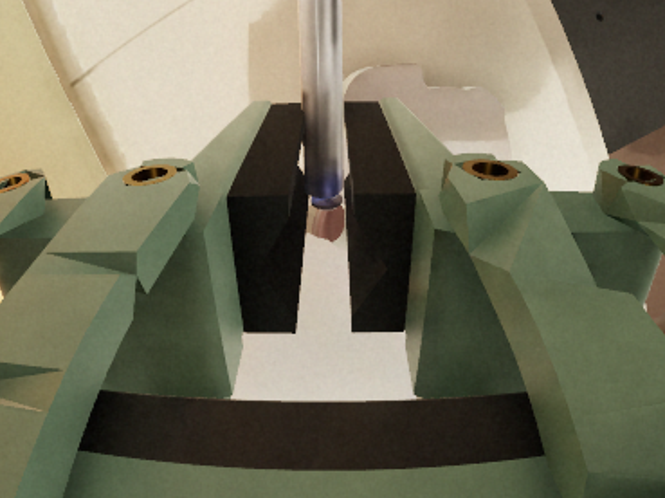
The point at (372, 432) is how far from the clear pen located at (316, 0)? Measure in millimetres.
78 millimetres
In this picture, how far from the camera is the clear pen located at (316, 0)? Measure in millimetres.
81 millimetres
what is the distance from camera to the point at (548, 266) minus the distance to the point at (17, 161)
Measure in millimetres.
-99 millimetres
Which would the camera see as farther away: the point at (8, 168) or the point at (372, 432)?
The point at (8, 168)
